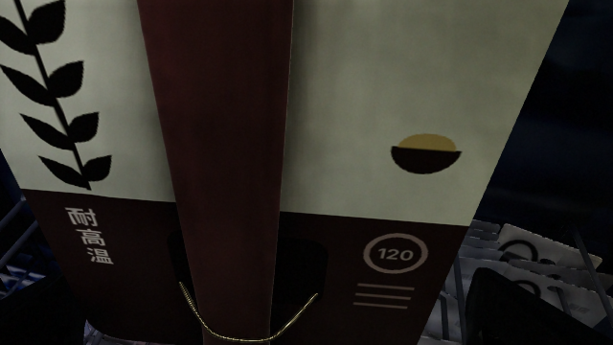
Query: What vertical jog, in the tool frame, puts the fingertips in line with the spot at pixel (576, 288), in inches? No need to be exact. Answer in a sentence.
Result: It's 8 inches down.
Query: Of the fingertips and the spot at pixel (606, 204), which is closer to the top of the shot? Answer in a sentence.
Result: The spot at pixel (606, 204) is nearer the top of the shot than the fingertips.
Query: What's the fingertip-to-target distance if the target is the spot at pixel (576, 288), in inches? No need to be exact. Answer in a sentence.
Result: It measures 15 inches.
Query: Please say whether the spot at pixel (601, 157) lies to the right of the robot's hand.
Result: yes
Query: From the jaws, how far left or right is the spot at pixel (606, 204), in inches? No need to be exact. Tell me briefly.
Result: About 12 inches right, I think.
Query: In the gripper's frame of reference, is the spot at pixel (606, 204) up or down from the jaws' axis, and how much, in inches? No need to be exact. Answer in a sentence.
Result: Go 6 inches down.
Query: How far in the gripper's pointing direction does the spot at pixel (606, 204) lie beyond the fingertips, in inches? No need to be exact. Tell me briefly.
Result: 10 inches more.
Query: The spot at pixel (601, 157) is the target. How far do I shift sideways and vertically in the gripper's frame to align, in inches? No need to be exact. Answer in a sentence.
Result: Move the gripper 11 inches right and 4 inches down.
